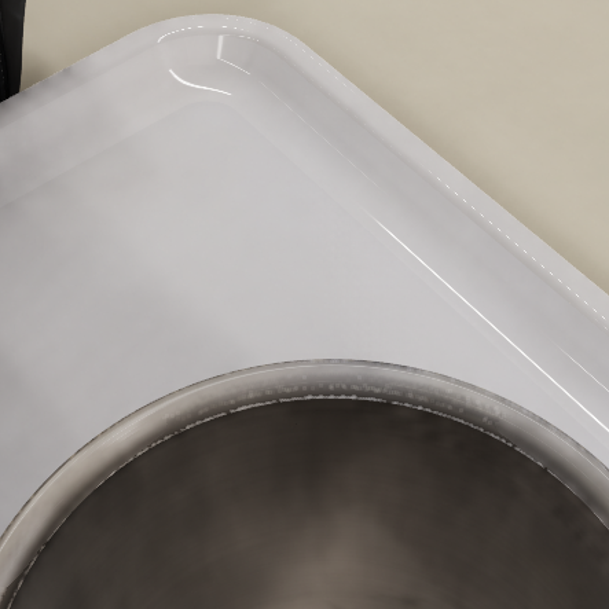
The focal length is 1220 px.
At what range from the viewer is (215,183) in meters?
0.295

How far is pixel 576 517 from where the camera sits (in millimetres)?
123

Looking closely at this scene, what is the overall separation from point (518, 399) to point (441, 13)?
0.126 meters

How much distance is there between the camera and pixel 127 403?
0.258 metres

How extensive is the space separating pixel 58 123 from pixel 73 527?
195 millimetres

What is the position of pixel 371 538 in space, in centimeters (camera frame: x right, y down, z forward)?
(0.8, 2.9, 15.1)

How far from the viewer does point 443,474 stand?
0.135 meters

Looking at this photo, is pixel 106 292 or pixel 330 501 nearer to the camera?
pixel 330 501

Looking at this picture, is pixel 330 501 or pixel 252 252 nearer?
pixel 330 501

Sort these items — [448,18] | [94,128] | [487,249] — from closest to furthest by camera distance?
[487,249] < [94,128] < [448,18]

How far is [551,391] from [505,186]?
61 mm

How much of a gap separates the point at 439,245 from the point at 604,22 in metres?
0.095

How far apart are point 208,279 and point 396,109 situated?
0.072 m

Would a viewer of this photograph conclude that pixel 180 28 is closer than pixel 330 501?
No

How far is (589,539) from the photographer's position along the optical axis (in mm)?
123

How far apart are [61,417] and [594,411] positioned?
112 mm

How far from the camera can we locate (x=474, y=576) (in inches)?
5.83

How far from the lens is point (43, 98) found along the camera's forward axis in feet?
0.984

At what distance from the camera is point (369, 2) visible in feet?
1.109

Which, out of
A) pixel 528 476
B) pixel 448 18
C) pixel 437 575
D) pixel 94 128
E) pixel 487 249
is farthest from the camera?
pixel 448 18

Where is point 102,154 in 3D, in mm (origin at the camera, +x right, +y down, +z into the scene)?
(-50, -37, 302)

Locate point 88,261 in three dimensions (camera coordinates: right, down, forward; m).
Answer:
(-0.050, -0.010, 0.281)

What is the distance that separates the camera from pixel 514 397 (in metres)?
0.257
